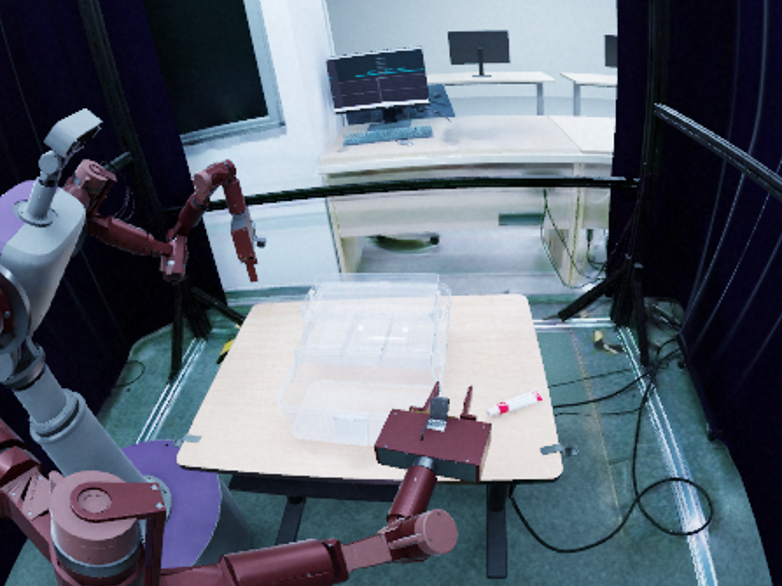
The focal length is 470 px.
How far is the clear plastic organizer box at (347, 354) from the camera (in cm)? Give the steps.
Actual size ≈ 30.5 cm
Opposite edges: (294, 349), (444, 364)
Apparent size = √((444 − 294)² + (364 − 349)²) = 151 px
Distance = focal length × actual size / apparent size = 470 × 30.5 / 151 = 94.9 cm
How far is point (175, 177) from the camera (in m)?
1.865
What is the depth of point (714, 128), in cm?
132.6
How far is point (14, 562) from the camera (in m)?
1.376
